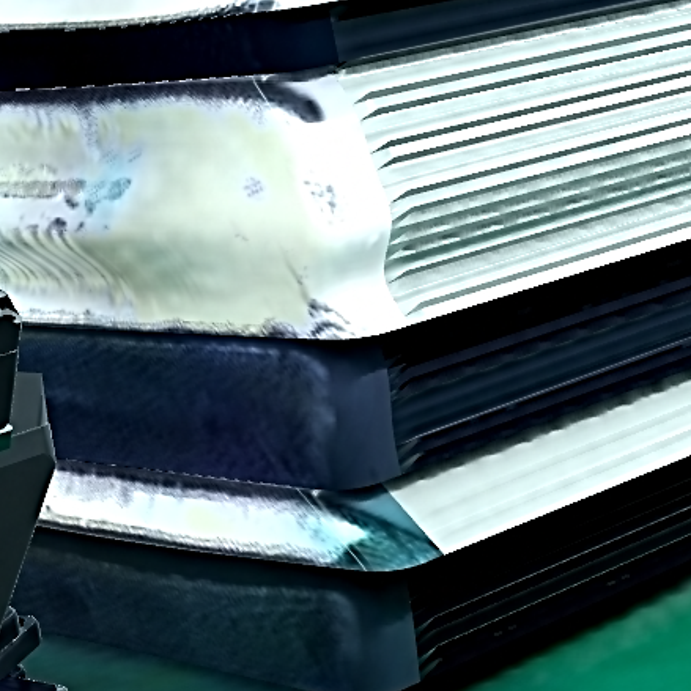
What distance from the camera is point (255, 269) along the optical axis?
649 millimetres

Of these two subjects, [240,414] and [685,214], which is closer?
[240,414]

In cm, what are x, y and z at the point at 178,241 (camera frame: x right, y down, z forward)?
(-4.4, -2.7, 66.5)

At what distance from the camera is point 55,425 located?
734 mm

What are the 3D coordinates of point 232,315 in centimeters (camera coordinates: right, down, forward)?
(-3.0, -0.8, 66.3)

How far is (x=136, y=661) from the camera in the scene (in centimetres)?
72.6

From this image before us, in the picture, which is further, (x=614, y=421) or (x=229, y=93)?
(x=614, y=421)

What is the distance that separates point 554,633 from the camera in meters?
0.74

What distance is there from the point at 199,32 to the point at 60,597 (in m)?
0.19

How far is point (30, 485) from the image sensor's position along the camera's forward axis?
462 mm

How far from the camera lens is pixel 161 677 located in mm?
709

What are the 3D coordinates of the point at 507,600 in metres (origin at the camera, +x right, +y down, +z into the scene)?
(0.044, 0.070, 0.696)

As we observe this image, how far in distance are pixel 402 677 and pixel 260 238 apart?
0.12 metres

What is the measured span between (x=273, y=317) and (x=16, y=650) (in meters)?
0.12

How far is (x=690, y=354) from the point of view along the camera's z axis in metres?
0.74

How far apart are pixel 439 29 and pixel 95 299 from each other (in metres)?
0.12

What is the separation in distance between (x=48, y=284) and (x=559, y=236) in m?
0.15

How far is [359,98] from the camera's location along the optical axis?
64.8cm

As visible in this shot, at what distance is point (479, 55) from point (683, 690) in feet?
0.59

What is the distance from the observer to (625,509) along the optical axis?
73.0 centimetres

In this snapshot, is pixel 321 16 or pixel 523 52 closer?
pixel 321 16
